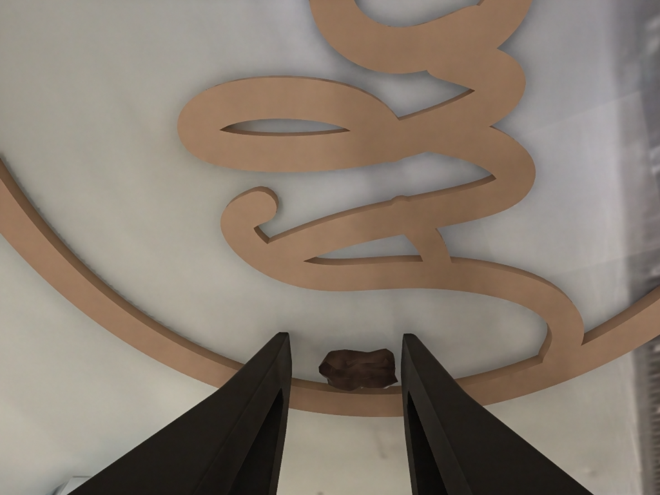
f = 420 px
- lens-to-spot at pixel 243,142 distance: 8.5 cm.
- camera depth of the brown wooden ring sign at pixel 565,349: 10.6 cm.
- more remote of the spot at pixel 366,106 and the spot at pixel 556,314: The spot at pixel 556,314.
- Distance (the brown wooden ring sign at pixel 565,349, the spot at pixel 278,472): 7.8 cm.
